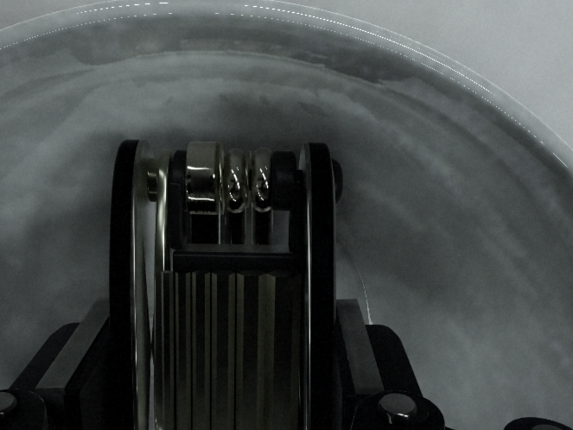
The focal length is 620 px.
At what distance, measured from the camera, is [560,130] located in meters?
0.165

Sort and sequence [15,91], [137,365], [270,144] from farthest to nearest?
1. [270,144]
2. [137,365]
3. [15,91]

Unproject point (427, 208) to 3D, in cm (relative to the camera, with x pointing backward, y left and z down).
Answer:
(-14.2, -3.2, -0.1)

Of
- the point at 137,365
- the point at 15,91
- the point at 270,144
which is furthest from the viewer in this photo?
the point at 270,144

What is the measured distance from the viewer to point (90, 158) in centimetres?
13.9

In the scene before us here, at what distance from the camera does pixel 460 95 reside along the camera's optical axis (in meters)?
0.082

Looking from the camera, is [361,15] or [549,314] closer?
[549,314]

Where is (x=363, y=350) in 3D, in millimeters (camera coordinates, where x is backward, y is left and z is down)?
(-106, -13, 23)

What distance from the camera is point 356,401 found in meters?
0.093

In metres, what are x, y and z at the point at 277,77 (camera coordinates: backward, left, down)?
(-0.115, 0.002, -0.026)

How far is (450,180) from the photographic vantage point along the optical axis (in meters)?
0.127

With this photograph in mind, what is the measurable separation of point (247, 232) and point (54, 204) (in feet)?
0.158

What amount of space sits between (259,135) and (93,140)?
0.037 meters

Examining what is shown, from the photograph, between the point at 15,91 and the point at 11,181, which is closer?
the point at 15,91

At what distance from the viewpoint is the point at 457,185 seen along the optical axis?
126 mm

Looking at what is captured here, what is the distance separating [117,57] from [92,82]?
1.9cm

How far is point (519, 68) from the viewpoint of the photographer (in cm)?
16.0

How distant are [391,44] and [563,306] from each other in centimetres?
6.4

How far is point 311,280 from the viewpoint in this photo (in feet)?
0.377

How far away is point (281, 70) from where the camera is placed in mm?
107

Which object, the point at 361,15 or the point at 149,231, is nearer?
the point at 149,231

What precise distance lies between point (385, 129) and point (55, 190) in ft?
0.247
